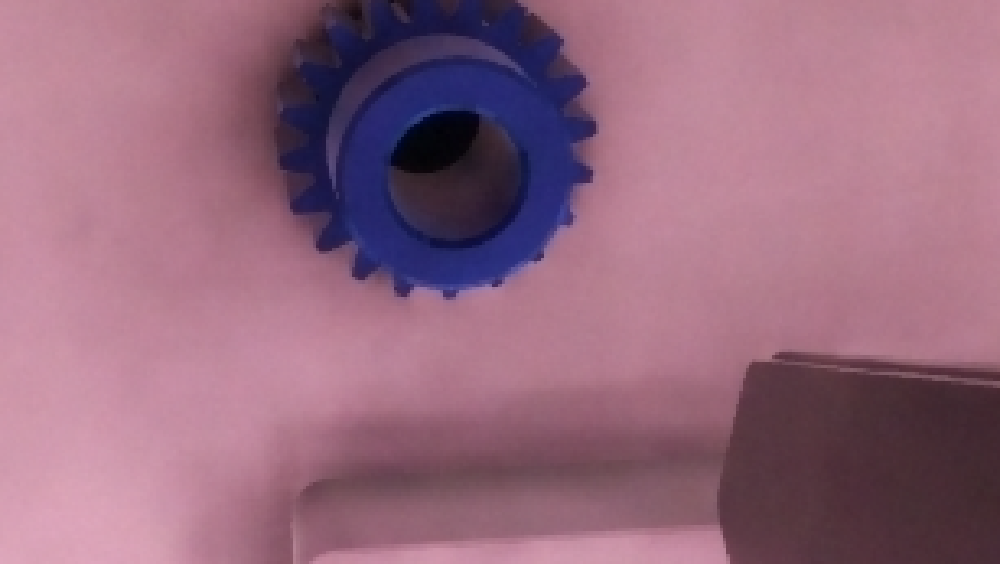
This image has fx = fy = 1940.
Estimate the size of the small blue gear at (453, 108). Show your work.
True size: about 2.2 cm
Endpoints: (340, 247), (531, 13)
Size in pixels = sqrt((531 - 340)^2 + (247 - 13)^2) = 302 px
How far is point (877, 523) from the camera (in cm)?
8.3
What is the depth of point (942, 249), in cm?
14.6
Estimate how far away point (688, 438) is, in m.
0.150
